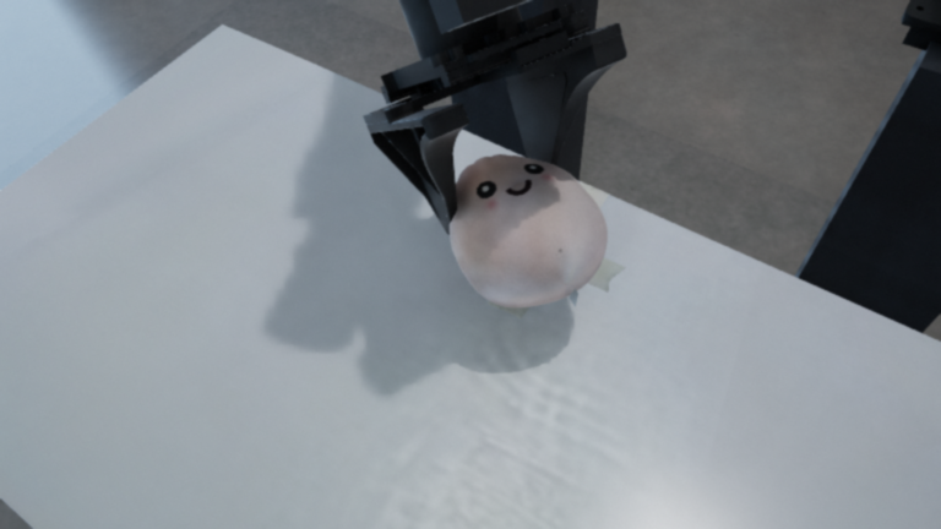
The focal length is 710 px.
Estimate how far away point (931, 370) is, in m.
0.43
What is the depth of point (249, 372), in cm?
45.8
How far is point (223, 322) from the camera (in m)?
0.48
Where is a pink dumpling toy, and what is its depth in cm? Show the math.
Pixel: (518, 255)
Endpoints: (449, 230), (607, 230)
Apparent span = 607 - 449 = 158 px
Real span ≈ 8.9 cm
Depth = focal length * real span / apparent span = 710 * 8.9 / 158 = 40.0 cm
